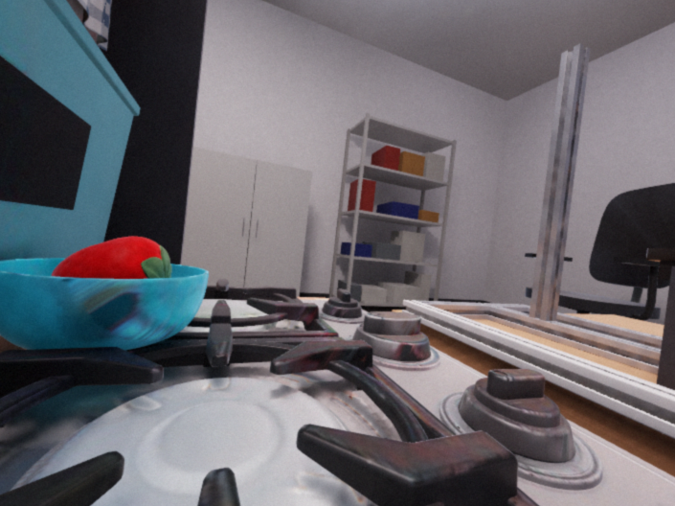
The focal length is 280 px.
[request] How far away does the knob at (523, 412) sit from the point where this was shot, in cm? Roughly is fine. Number only.
[reply] 9
[request] Under 4 cm from the camera, the blue bowl at (7, 300)? (yes/no)
[reply] no
[request] Which sits closer to the camera, point (54, 384) or point (330, 352), in this frame?
[reply] point (54, 384)
